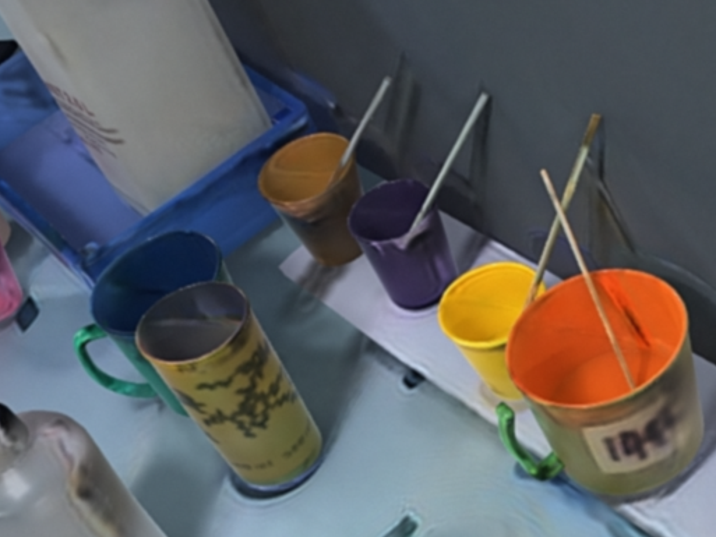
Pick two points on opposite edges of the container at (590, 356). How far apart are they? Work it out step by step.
Physical span ≈ 12.3 cm
Edges: (578, 274), (611, 494)
Span in the image = √((611 - 578)² + (494 - 274)²) = 222 px
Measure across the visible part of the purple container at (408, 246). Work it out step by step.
Physical span ≈ 8.4 cm
Edges: (378, 185), (436, 302)
Span in the image = √((436 - 378)² + (302 - 185)²) = 131 px
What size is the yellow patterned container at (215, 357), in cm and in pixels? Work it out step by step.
Physical span ≈ 13.3 cm
Edges: (170, 294), (306, 470)
Span in the image = √((306 - 170)² + (470 - 294)²) = 222 px
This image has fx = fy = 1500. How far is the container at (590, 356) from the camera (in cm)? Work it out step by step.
Depth = focal length × physical span / span in the image = 1500 × 12.3 / 222 = 83.1 cm
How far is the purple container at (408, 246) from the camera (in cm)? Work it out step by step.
Depth = focal length × physical span / span in the image = 1500 × 8.4 / 131 = 96.2 cm
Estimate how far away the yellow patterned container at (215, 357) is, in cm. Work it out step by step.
Depth = focal length × physical span / span in the image = 1500 × 13.3 / 222 = 89.9 cm
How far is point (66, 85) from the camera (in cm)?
97.2
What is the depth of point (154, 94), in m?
0.980
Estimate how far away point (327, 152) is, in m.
1.026
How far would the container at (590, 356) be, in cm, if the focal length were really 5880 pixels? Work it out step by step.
Depth = focal length × physical span / span in the image = 5880 × 12.3 / 222 = 325.8 cm
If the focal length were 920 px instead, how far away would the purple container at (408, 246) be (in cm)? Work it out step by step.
Depth = focal length × physical span / span in the image = 920 × 8.4 / 131 = 59.0 cm
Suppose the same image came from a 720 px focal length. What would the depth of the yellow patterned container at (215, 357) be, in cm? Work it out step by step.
Depth = focal length × physical span / span in the image = 720 × 13.3 / 222 = 43.1 cm
